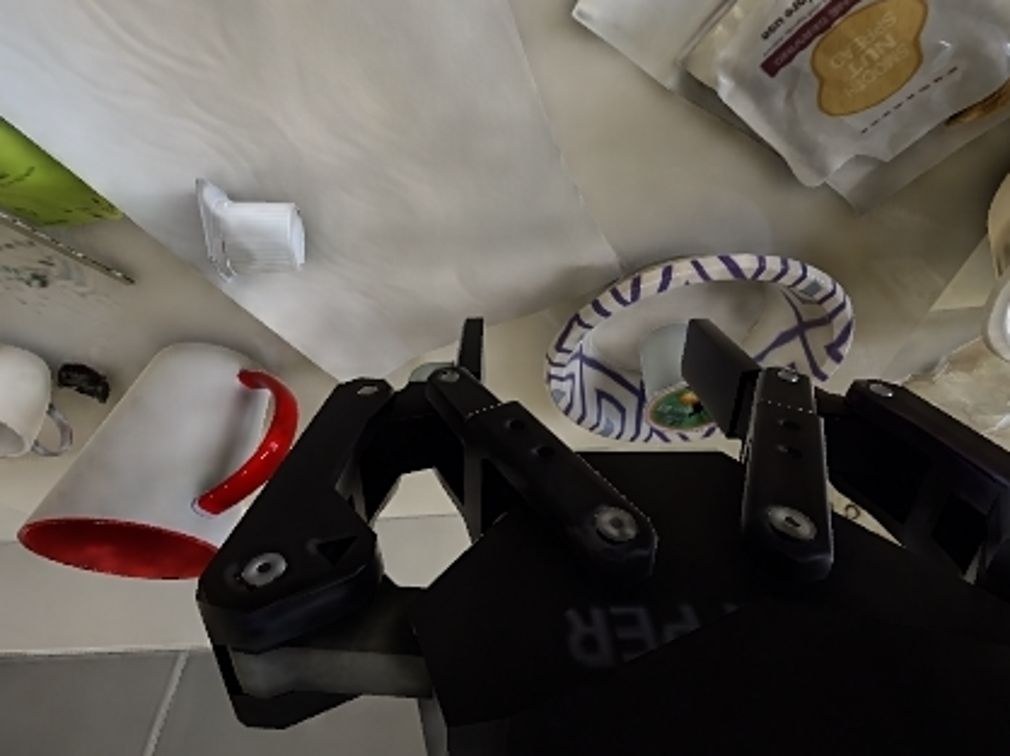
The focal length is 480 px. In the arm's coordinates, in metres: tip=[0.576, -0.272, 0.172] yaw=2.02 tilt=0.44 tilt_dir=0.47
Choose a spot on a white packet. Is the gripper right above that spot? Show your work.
White packet: at (822, 49)
Spot straight below the gripper: (560, 211)
Gap right in the image ≈ 0.079 m
Gap up in the image ≈ 0.073 m
Image right, in the arm's axes = (cos(yaw), sin(yaw)) = (cos(2.02), sin(2.02)) = (-0.434, 0.901)
Image up, in the arm's axes = (-sin(yaw), cos(yaw)) = (-0.901, -0.434)
Move = gap right * image right + gap up * image up = 0.079 * (-0.434, 0.901) + 0.073 * (-0.901, -0.434) = (-0.100, 0.039) m
Goal = tip + move = (0.576, -0.272) + (-0.100, 0.039) = (0.476, -0.233) m
Distance to move = sqrt((-0.100)^2 + 0.039^2) = 0.107 m
Lined up (within 0.02 m)? 0.107 >= 0.02, so no
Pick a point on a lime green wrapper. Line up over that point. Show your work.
Lime green wrapper: at (51, 187)
Spot straight below the gripper: (560, 211)
Gap right in the image ≈ -0.207 m
Gap up in the image ≈ 0.020 m
Image right, in the arm's axes = (cos(yaw), sin(yaw)) = (cos(2.02), sin(2.02)) = (-0.434, 0.901)
Image up, in the arm's axes = (-sin(yaw), cos(yaw)) = (-0.901, -0.434)
Move = gap right * image right + gap up * image up = -0.207 * (-0.434, 0.901) + 0.020 * (-0.901, -0.434) = (0.072, -0.195) m
Goal = tip + move = (0.576, -0.272) + (0.072, -0.195) = (0.648, -0.467) m
Distance to move = sqrt(0.072^2 + (-0.195)^2) = 0.208 m
Lined up before moving (within 0.02 m)? 0.208 >= 0.02, so no
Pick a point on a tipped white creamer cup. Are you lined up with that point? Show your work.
Tipped white creamer cup: at (257, 230)
Spot straight below the gripper: (560, 211)
Gap right in the image ≈ -0.124 m
Gap up in the image ≈ 0.010 m, after correcting for the viewing angle (in raw pixels, the point is below the landing spot)
Image right, in the arm's axes = (cos(yaw), sin(yaw)) = (cos(2.02), sin(2.02)) = (-0.434, 0.901)
Image up, in the arm's axes = (-sin(yaw), cos(yaw)) = (-0.901, -0.434)
Move = gap right * image right + gap up * image up = -0.124 * (-0.434, 0.901) + 0.010 * (-0.901, -0.434) = (0.045, -0.116) m
Goal = tip + move = (0.576, -0.272) + (0.045, -0.116) = (0.621, -0.388) m
Distance to move = sqrt(0.045^2 + (-0.116)^2) = 0.124 m
Lined up (within 0.02 m)? 0.124 >= 0.02, so no
